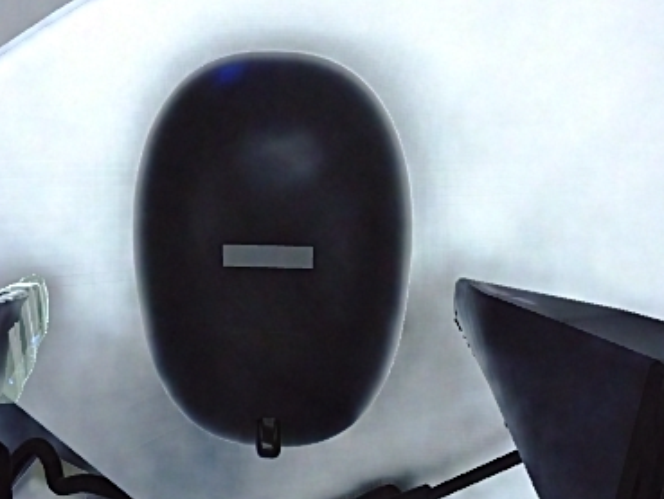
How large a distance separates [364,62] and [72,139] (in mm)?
67

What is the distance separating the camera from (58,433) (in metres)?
0.23

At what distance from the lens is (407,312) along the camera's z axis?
0.664 ft

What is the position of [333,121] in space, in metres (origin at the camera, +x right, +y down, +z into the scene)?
(0.000, -0.024, 0.145)

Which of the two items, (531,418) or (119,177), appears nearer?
(531,418)

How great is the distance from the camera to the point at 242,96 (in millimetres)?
144

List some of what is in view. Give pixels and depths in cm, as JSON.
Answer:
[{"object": "mouse", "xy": [288, 177], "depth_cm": 14.4}]

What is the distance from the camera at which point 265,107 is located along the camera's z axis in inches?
5.63

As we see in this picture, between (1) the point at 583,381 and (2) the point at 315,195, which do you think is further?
(2) the point at 315,195

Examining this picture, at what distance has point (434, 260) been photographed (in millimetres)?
193

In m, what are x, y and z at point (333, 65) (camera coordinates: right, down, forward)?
(0.000, -0.036, 0.153)

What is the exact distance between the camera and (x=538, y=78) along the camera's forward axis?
6.60 inches

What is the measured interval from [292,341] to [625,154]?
0.09 metres

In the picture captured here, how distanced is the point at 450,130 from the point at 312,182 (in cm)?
4.4

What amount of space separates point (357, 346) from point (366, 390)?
0.02 metres

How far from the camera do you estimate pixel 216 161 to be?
14.3cm

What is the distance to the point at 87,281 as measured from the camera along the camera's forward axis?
194 millimetres
